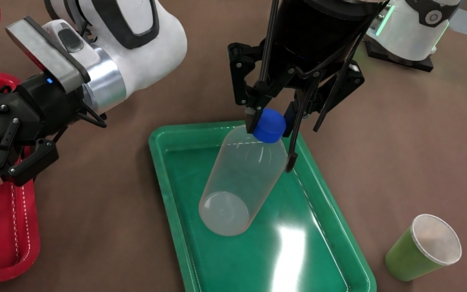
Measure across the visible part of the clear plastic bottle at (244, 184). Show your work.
Real span ≈ 7.7 cm
Edge pixels: (211, 171), (268, 194)
Span in pixels = √((268 - 211)² + (194 - 171)²) = 61 px
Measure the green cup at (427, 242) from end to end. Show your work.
Real span ≈ 10.5 cm
Edge pixels: (385, 258), (455, 232)
Span in pixels = √((455 - 385)² + (258 - 232)²) = 75 px
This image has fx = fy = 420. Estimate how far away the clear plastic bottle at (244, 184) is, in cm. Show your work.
Depth = focal length · real span / span in pixels = 420 · 7.7 / 61 = 53.0 cm
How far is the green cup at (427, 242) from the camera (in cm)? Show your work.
Depth = focal length · real span / span in pixels = 420 · 10.5 / 75 = 58.8 cm
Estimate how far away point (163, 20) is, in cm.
58.4
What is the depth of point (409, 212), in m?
0.710
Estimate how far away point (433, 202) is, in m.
0.740
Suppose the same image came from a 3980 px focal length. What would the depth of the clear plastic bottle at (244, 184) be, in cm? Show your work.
Depth = focal length · real span / span in pixels = 3980 · 7.7 / 61 = 502.4 cm
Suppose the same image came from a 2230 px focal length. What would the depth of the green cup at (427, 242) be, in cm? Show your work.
Depth = focal length · real span / span in pixels = 2230 · 10.5 / 75 = 312.2 cm
